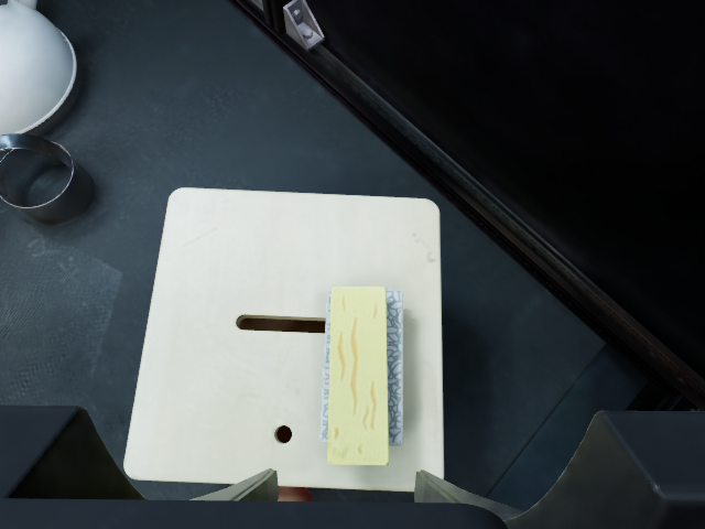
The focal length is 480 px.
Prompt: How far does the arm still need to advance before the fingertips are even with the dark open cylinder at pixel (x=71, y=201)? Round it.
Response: about 24 centimeters

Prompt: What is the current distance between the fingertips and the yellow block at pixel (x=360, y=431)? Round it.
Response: about 5 centimeters

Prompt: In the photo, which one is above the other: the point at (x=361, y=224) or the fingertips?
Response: the point at (x=361, y=224)

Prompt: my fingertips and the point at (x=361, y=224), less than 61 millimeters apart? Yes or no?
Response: no

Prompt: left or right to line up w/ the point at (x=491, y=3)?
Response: right

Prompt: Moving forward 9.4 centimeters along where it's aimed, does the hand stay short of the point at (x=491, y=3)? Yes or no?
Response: yes

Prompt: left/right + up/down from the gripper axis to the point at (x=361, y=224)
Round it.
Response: 1 centimeter right, 3 centimeters up

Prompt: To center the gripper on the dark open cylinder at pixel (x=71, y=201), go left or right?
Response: left

